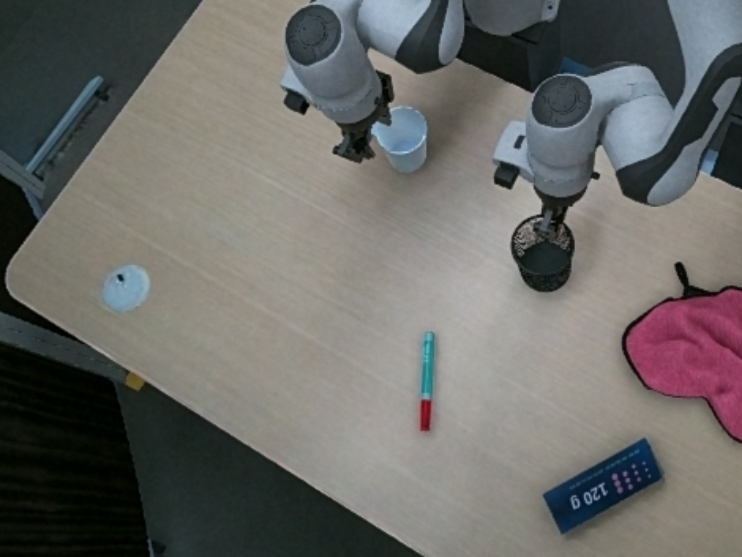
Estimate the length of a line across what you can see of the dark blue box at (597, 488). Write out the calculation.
Real size ≈ 16.5 cm
Edges: (551, 514), (656, 456)
Size in pixels = √((656 − 551)² + (514 − 456)²) = 120 px
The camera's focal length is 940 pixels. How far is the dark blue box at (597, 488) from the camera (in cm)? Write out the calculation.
Distance = focal length × real size ÷ size in pixels = 940 × 16.5 ÷ 120 = 129.2 cm
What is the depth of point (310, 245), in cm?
150.8
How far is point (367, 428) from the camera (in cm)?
139.3
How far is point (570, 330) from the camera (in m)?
1.42
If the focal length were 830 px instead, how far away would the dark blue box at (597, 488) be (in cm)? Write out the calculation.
Distance = focal length × real size ÷ size in pixels = 830 × 16.5 ÷ 120 = 114.1 cm
